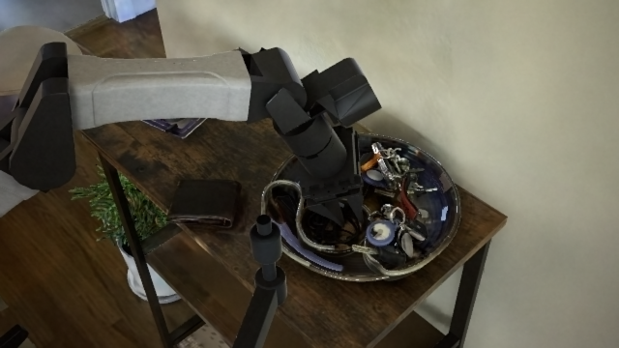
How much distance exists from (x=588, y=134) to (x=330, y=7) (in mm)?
445

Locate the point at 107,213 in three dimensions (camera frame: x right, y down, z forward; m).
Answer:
(-0.481, 0.093, 1.586)

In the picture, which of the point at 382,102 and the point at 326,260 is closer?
the point at 326,260

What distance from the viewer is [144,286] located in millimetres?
1451

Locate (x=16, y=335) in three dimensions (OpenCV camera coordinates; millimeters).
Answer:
(-347, 192, 790)

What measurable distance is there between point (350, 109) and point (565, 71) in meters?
0.26

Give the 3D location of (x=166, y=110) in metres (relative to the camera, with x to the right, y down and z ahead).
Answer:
(-0.148, -0.066, 0.692)

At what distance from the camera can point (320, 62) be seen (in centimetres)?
114.0

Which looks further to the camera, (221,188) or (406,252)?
(221,188)

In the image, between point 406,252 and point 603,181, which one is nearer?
point 603,181

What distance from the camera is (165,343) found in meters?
1.60

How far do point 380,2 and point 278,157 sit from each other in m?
0.30

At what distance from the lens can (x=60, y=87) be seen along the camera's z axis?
0.62 metres

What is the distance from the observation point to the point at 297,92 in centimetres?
71.4

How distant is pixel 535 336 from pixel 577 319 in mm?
112

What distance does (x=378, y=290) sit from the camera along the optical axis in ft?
2.93

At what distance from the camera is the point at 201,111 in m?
0.70

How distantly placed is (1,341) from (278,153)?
494mm

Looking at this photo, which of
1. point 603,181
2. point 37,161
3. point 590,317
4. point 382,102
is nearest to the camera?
point 37,161

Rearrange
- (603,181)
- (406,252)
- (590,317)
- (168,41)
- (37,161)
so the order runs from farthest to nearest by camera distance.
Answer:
1. (168,41)
2. (590,317)
3. (406,252)
4. (603,181)
5. (37,161)

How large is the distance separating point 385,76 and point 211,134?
311mm

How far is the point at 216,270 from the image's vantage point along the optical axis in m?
1.34

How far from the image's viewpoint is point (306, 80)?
0.77 metres
